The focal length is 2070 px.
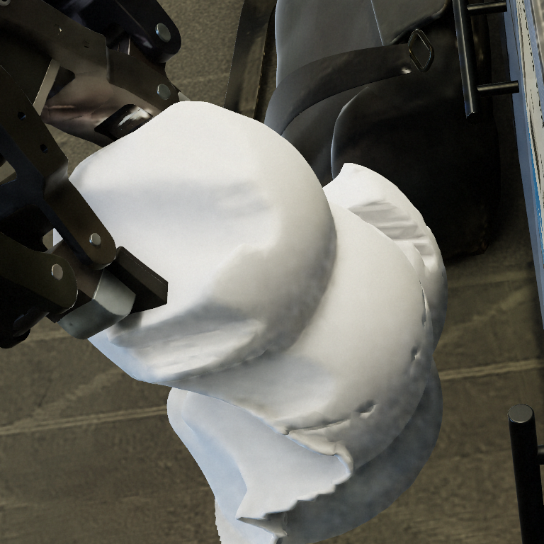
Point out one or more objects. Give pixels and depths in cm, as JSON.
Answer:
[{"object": "white crumpled paper", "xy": [272, 273], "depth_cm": 53.5}]

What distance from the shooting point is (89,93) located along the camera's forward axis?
1.831ft

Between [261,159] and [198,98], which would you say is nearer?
[261,159]

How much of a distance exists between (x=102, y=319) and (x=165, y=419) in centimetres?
125.0

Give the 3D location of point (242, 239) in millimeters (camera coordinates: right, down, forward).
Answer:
(-8, -9, 539)

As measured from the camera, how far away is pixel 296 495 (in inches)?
22.62

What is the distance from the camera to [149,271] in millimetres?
538

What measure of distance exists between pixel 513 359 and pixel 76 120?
1.215 meters

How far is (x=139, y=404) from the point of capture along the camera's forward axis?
1.789m

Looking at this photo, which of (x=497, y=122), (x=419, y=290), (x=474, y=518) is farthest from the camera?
(x=497, y=122)

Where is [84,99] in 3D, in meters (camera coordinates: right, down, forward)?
(-0.051, -0.047, 0.560)

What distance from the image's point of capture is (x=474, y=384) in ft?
5.703

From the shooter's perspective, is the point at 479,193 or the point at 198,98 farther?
the point at 198,98

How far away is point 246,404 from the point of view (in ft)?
1.839

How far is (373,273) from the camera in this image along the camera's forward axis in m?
0.565

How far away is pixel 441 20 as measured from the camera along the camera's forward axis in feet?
5.594

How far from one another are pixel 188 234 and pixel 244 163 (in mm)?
24

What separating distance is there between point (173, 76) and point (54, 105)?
61.15 inches
